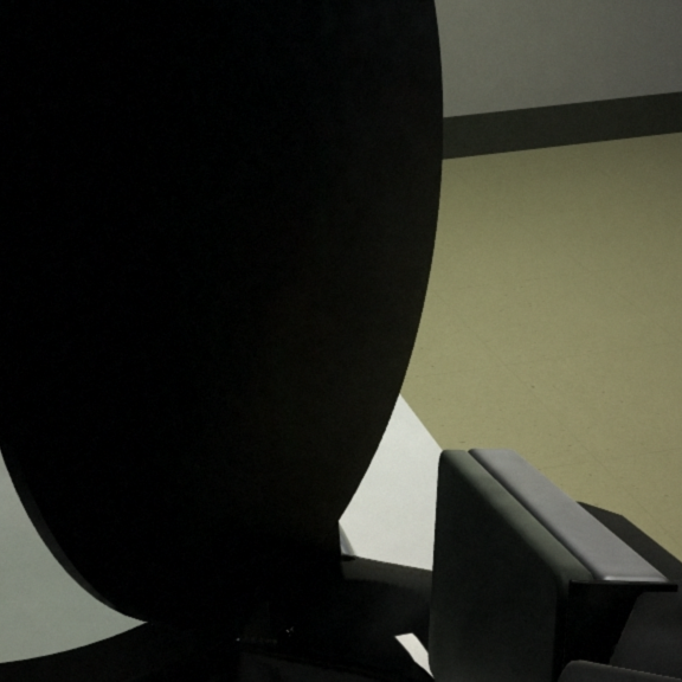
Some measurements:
1. How long is a straight line from the fingertips to the point at (347, 100)? Report lengths in centimetres.
9.4
2. Should you shift left or right to be lined up with the point at (313, 115)?
right
3. Forward gap along the gripper's pointing direction between gripper tips and the point at (313, 115)? Report lengths in centimetres.
6.8
4. what in-plane offset gets the end effector aligned with the point at (364, 294) in the wrist cam view
Report lengths in centimetres. Positive means right and up.
(3.9, 1.1)
